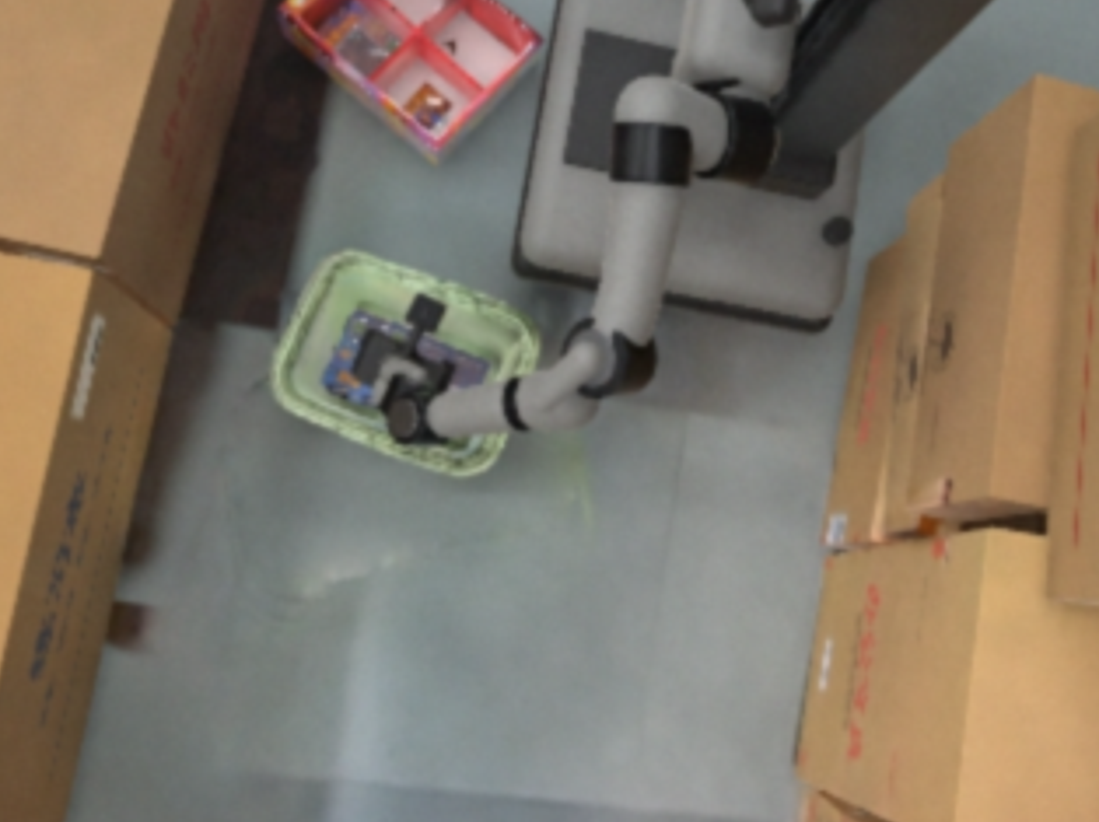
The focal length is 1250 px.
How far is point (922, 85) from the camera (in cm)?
209.9
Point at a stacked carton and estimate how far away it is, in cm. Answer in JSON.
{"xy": [957, 428], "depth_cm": 146.8}
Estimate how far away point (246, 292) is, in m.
1.81
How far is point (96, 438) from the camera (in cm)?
149.9
